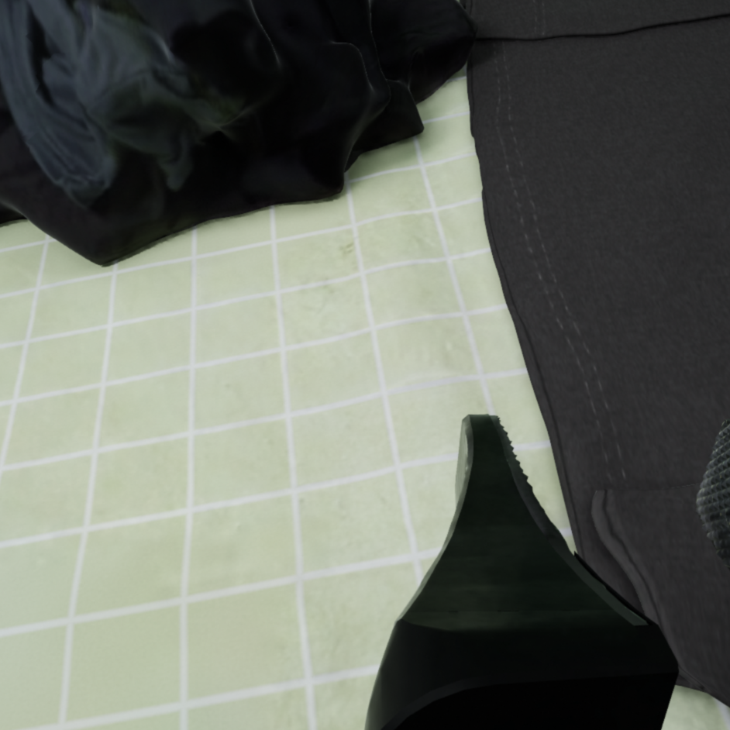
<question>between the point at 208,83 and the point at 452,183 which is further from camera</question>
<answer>the point at 452,183</answer>
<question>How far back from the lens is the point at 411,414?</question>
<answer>29.6 centimetres</answer>
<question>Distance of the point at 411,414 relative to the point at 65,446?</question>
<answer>16.7 centimetres</answer>
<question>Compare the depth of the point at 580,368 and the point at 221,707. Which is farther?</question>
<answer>the point at 580,368</answer>
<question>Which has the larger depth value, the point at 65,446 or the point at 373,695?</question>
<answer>the point at 65,446</answer>
